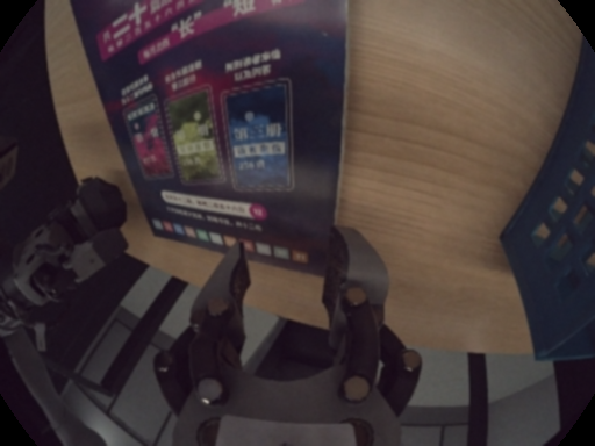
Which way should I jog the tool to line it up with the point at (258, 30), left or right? left
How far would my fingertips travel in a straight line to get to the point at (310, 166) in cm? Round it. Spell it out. five centimetres
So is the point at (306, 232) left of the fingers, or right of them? right
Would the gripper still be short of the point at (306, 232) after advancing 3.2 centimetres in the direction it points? nope
